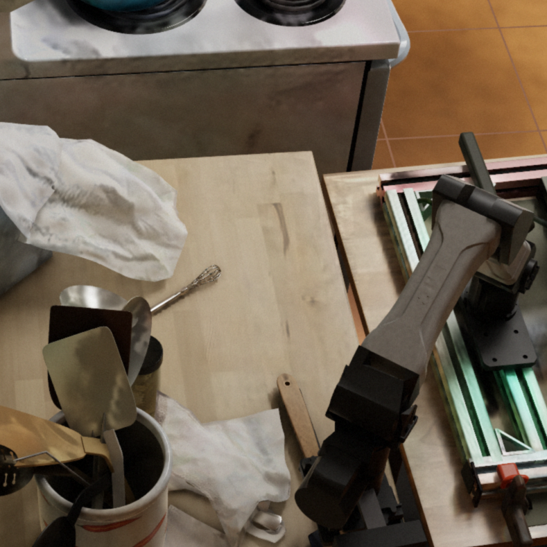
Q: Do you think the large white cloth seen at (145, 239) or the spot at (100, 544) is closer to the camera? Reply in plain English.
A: Looks like the spot at (100, 544).
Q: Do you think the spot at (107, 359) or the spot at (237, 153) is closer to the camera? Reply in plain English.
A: Looks like the spot at (107, 359).
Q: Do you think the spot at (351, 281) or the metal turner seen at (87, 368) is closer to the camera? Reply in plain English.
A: Looks like the metal turner seen at (87, 368).
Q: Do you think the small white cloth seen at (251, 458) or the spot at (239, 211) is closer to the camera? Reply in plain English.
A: Looks like the small white cloth seen at (251, 458).
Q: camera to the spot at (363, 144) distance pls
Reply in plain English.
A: Looks like 2.43m.
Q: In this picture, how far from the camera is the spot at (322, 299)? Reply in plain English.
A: The camera is 1.94m from the spot at (322, 299).
